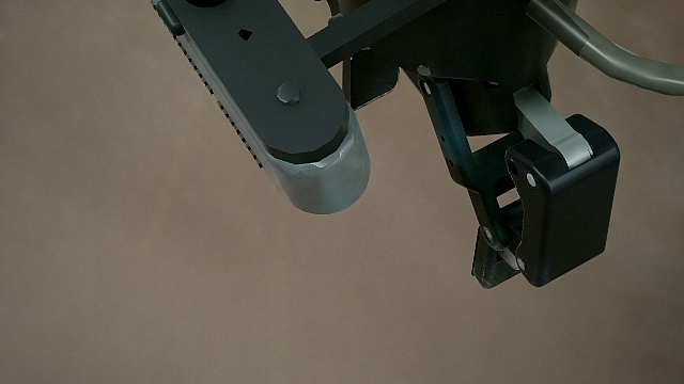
The actual distance between the spot at pixel (484, 32) and the spot at pixel (119, 310) is close to 49.5 cm.
Comparing how far the spot at pixel (673, 348) and the spot at pixel (484, 32) are from the camera, the nearer is the spot at pixel (484, 32).
The scene depth at the spot at pixel (119, 310) is 85.2 cm.
